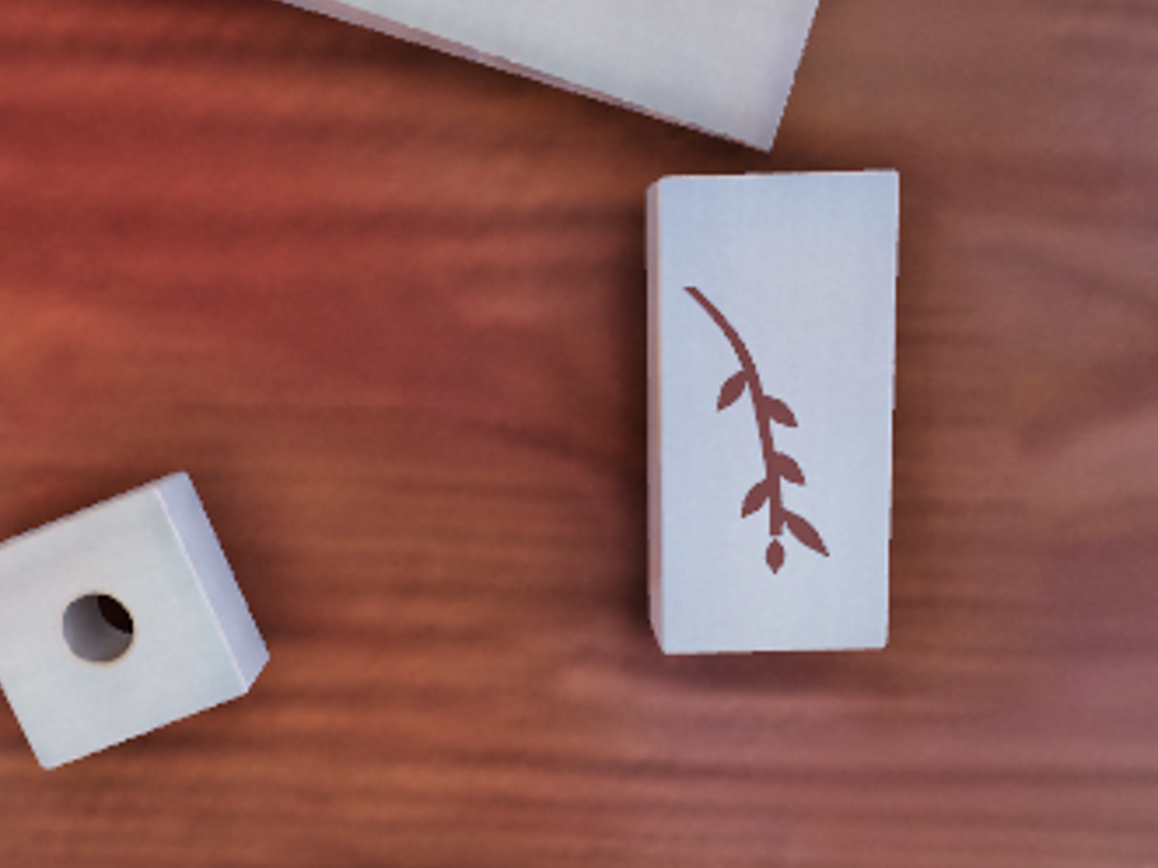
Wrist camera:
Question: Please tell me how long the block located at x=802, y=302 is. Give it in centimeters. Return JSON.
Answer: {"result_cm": 6}

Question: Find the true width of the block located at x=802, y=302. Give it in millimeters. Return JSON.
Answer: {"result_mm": 31}

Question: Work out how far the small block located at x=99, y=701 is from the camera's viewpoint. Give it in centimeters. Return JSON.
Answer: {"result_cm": 16}

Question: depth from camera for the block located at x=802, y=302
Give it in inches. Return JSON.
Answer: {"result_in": 6}

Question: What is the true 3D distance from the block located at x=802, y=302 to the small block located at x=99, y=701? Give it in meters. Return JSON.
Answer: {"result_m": 0.10}

